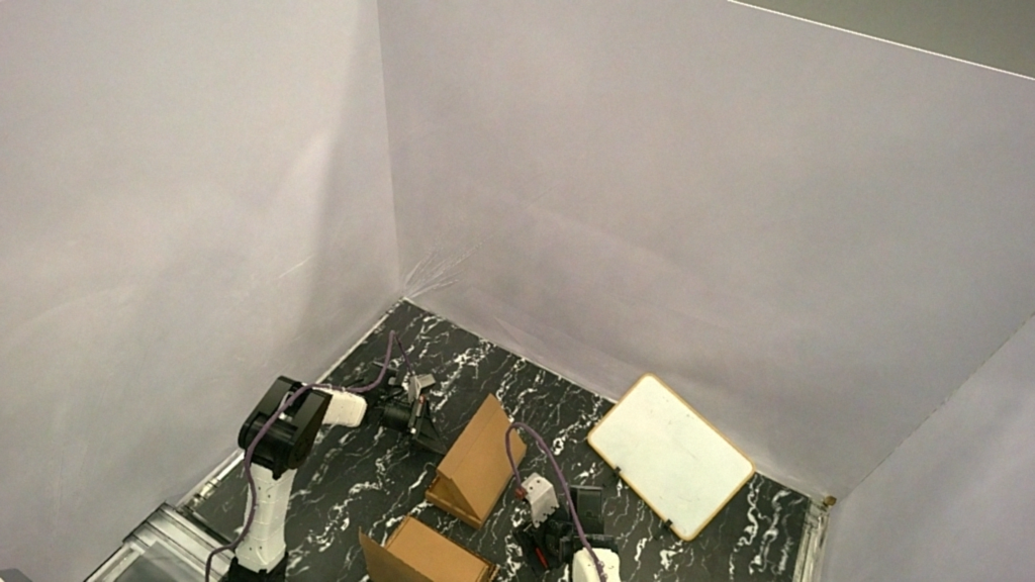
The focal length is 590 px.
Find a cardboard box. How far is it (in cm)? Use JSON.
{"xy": [463, 482], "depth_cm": 115.1}
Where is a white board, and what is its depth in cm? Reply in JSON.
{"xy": [635, 442], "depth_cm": 130.1}
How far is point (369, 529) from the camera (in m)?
1.19
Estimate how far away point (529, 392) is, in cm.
145.5
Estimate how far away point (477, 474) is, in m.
1.18
